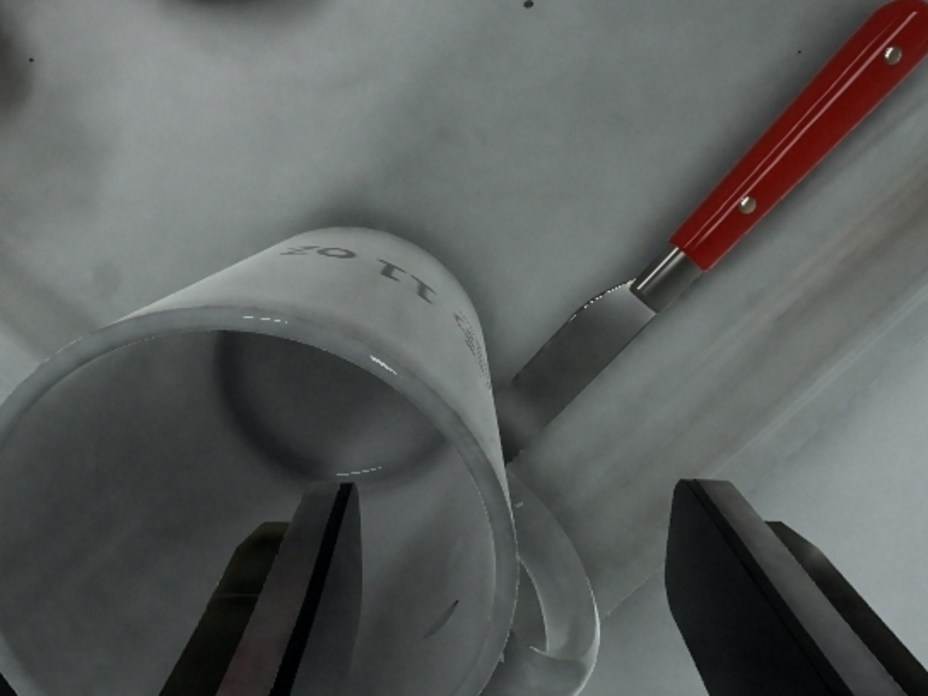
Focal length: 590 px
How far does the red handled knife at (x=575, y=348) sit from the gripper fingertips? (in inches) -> 3.6 inches
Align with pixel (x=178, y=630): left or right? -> left
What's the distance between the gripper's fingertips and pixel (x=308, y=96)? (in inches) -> 5.0 inches
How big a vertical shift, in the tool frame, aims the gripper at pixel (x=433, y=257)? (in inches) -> up by 0.9 inches
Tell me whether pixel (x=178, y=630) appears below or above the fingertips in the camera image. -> below
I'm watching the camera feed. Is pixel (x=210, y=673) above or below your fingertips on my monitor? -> below
